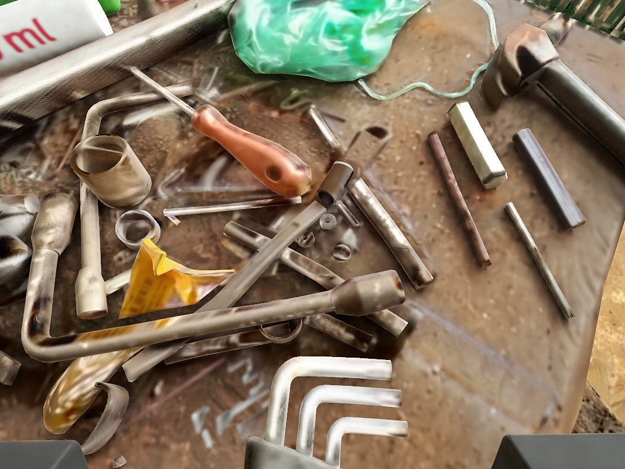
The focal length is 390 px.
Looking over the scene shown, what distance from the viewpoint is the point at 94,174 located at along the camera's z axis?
26.0cm

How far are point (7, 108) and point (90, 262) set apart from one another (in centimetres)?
14.6

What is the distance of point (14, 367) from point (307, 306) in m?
0.177

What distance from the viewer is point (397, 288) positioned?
0.223 metres

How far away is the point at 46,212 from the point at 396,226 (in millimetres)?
237

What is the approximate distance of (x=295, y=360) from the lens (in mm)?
148

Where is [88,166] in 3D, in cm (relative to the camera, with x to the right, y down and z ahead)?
(-15.7, -4.8, 28.1)

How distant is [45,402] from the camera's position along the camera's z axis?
0.230 m

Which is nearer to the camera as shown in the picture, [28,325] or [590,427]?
[28,325]

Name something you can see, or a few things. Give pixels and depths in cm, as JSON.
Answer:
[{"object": "hammer", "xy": [522, 49], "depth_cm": 32.6}, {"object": "beige hollow cylinder", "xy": [102, 174], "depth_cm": 25.9}, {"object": "long silver bar", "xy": [3, 108], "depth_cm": 29.9}]

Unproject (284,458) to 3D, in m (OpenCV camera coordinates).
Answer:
(-0.009, 0.078, 0.136)

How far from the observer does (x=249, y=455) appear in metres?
0.135

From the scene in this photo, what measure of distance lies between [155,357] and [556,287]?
10.13 inches

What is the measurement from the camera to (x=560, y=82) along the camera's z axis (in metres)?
0.322

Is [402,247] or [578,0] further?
[578,0]

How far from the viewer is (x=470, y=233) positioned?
271 millimetres

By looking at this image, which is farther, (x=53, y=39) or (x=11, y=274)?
(x=53, y=39)

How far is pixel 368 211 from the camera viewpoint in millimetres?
275
